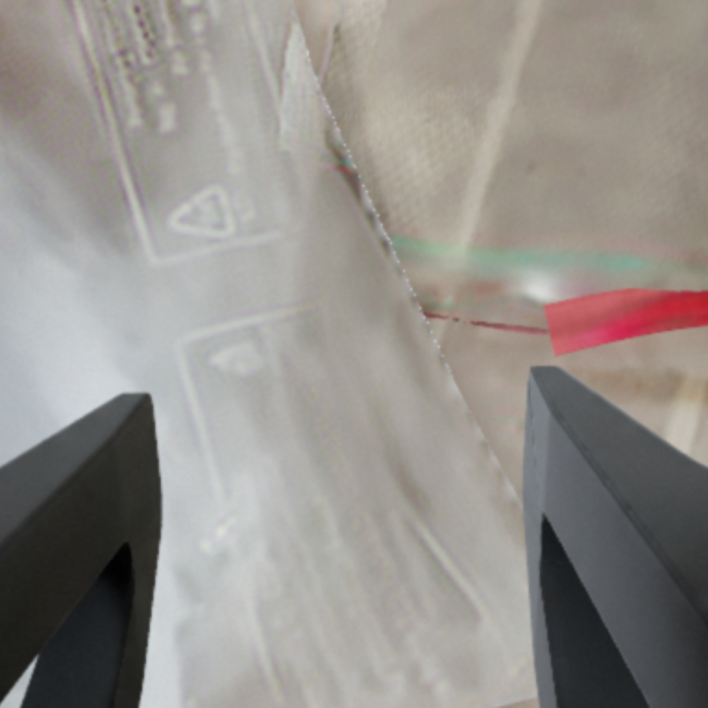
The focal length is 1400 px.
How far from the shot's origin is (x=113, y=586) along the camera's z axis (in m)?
0.120

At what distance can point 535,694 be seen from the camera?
231mm

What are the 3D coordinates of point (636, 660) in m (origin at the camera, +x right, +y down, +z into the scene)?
(0.016, 0.018, 0.081)

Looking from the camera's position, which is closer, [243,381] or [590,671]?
[590,671]

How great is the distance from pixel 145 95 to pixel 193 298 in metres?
0.038

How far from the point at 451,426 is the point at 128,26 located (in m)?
0.091

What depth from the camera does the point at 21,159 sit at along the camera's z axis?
24.7 cm

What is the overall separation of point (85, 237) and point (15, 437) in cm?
3.7

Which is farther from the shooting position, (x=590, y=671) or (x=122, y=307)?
(x=122, y=307)

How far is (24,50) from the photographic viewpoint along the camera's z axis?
246mm

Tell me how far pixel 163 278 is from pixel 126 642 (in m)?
0.134

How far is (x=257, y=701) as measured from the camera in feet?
0.793

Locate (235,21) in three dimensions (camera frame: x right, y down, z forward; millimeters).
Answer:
(-22, -61, 254)

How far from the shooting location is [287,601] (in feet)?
0.788

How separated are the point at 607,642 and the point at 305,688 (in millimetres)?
134

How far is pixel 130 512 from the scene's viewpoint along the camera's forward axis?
4.64 inches

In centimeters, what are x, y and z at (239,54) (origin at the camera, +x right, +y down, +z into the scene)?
(-2.1, -5.4, 25.3)

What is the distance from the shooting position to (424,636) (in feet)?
0.771

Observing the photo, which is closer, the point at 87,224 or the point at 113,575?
the point at 113,575

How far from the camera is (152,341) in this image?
24.5cm
